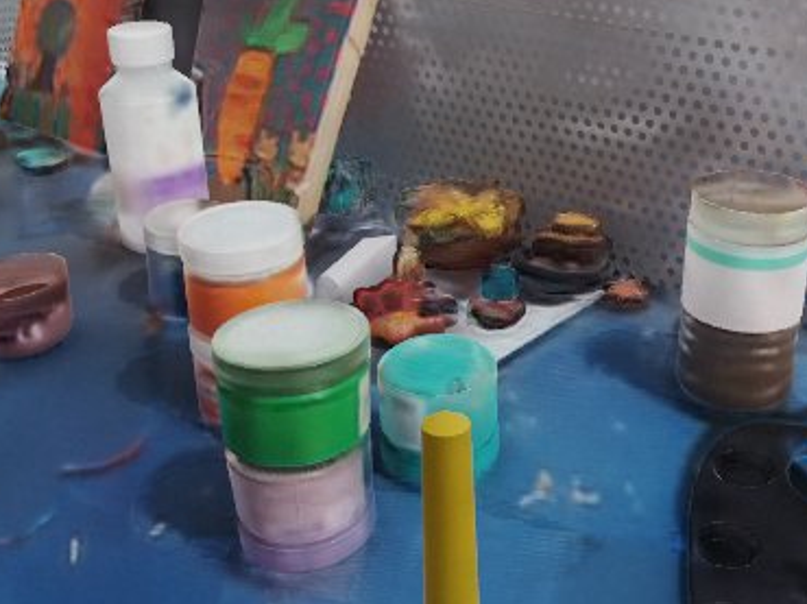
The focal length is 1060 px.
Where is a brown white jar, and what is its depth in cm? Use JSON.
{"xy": [764, 293], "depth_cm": 53.4}
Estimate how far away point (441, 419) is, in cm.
6.7
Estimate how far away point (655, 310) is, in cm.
67.4
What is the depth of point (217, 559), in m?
0.47
